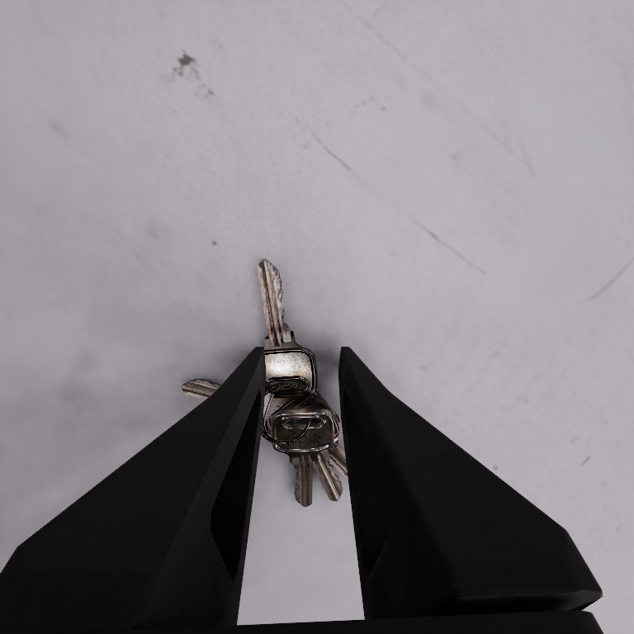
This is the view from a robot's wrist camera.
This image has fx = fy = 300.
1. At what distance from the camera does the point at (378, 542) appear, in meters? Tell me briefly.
The point at (378, 542) is at a depth of 0.081m.
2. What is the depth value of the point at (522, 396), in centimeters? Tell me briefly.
Seen from the camera, the point at (522, 396) lies at a depth of 12.8cm.
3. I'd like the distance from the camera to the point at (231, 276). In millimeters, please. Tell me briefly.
From where the picture was taken, the point at (231, 276) is about 105mm away.
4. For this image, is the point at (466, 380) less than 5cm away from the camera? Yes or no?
no
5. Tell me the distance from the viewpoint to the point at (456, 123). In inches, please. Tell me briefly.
Looking through the camera, the point at (456, 123) is about 3.8in away.
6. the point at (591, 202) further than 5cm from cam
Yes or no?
yes
